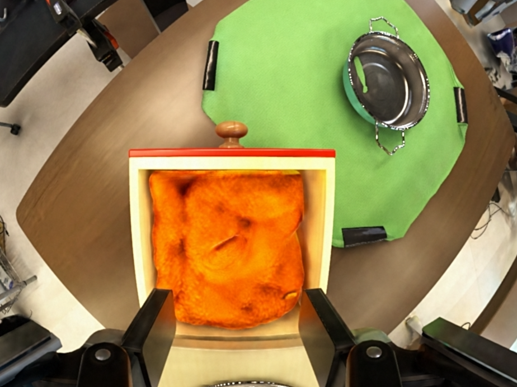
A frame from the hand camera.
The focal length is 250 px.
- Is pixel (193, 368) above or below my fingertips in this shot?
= below
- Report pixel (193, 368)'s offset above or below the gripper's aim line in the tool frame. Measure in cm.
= down 6.8
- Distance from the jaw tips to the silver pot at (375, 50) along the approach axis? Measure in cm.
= 13.5
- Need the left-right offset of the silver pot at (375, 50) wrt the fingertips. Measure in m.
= right 0.151
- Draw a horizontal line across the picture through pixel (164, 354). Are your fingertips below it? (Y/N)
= N
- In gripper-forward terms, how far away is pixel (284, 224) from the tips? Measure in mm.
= 62
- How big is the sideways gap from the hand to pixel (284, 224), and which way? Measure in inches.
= right 1.2
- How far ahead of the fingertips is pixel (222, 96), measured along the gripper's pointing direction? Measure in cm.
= 13.7
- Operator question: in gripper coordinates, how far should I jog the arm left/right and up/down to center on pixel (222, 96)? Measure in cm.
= left 1.2, up 11.8
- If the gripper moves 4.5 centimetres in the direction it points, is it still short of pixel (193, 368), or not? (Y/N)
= N
